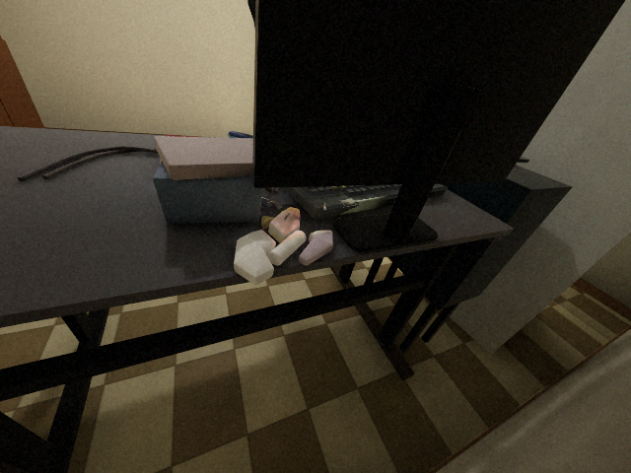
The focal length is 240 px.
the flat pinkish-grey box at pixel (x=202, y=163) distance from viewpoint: 344 mm
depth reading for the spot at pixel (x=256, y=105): 253 mm
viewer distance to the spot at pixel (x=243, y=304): 1172 mm
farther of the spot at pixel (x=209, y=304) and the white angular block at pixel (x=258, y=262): the spot at pixel (x=209, y=304)
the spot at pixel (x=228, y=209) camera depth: 405 mm
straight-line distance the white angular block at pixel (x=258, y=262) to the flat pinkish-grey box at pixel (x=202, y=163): 164 mm
